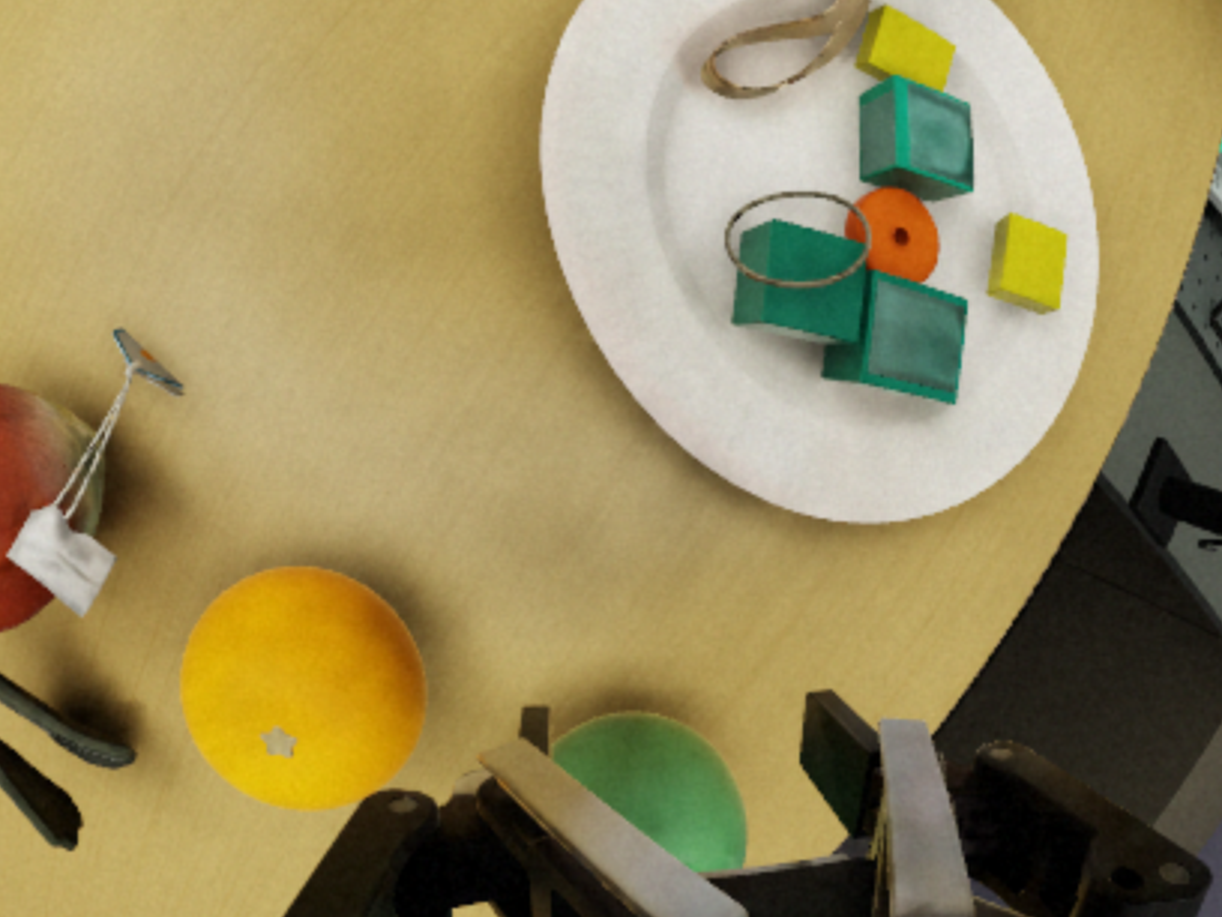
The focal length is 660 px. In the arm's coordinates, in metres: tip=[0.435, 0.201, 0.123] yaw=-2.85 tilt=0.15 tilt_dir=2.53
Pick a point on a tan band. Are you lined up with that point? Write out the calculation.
Tan band: pixel (840, 22)
Where the gripper would land: (624, 624)
Offset right in the picture ≈ 0.078 m
Offset up in the picture ≈ 0.215 m
Picture right, in the arm's axes = (cos(yaw), sin(yaw)) = (cos(-2.85), sin(-2.85)) = (-0.958, -0.287)
Picture up, in the arm's axes = (-sin(yaw), cos(yaw)) = (0.287, -0.958)
Move = offset right · picture right + offset up · picture up = 0.078 · (-0.958, -0.287) + 0.215 · (0.287, -0.958) = (-0.013, -0.228) m
Target = tip + move = (0.435, 0.201) + (-0.013, -0.228) = (0.422, -0.027) m
Length of the move = √((-0.013)² + (-0.228)²) = 0.228 m
Lined up (within 0.02 m)? 0.228 ≥ 0.02, so no
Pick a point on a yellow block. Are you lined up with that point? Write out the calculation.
Yellow block: pixel (1031, 250)
Where the gripper would land: (624, 624)
Offset right in the picture ≈ 0.153 m
Offset up in the picture ≈ 0.140 m
Picture right, in the arm's axes = (cos(yaw), sin(yaw)) = (cos(-2.85), sin(-2.85)) = (-0.958, -0.287)
Picture up, in the arm's axes = (-sin(yaw), cos(yaw)) = (0.287, -0.958)
Move = offset right · picture right + offset up · picture up = 0.153 · (-0.958, -0.287) + 0.140 · (0.287, -0.958) = (-0.106, -0.178) m
Target = tip + move = (0.435, 0.201) + (-0.106, -0.178) = (0.329, 0.023) m
Length of the move = √((-0.106)² + (-0.178)²) = 0.207 m
Lined up (within 0.02 m)? 0.207 ≥ 0.02, so no
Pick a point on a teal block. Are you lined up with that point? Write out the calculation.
Teal block: pixel (909, 157)
Where the gripper would land: (624, 624)
Offset right in the picture ≈ 0.090 m
Offset up in the picture ≈ 0.161 m
Picture right, in the arm's axes = (cos(yaw), sin(yaw)) = (cos(-2.85), sin(-2.85)) = (-0.958, -0.287)
Picture up, in the arm's axes = (-sin(yaw), cos(yaw)) = (0.287, -0.958)
Move = offset right · picture right + offset up · picture up = 0.090 · (-0.958, -0.287) + 0.161 · (0.287, -0.958) = (-0.040, -0.180) m
Target = tip + move = (0.435, 0.201) + (-0.040, -0.180) = (0.395, 0.021) m
Length of the move = √((-0.040)² + (-0.180)²) = 0.184 m
Lined up (within 0.02 m)? 0.184 ≥ 0.02, so no
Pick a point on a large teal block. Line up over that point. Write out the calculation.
Large teal block: pixel (932, 340)
Where the gripper would land: (624, 624)
Offset right in the picture ≈ 0.097 m
Offset up in the picture ≈ 0.100 m
Picture right, in the arm's axes = (cos(yaw), sin(yaw)) = (cos(-2.85), sin(-2.85)) = (-0.958, -0.287)
Picture up, in the arm's axes = (-sin(yaw), cos(yaw)) = (0.287, -0.958)
Move = offset right · picture right + offset up · picture up = 0.097 · (-0.958, -0.287) + 0.100 · (0.287, -0.958) = (-0.064, -0.124) m
Target = tip + move = (0.435, 0.201) + (-0.064, -0.124) = (0.371, 0.077) m
Length of the move = √((-0.064)² + (-0.124)²) = 0.140 m
Lined up to begin with (within 0.02 m)? 0.140 ≥ 0.02, so no
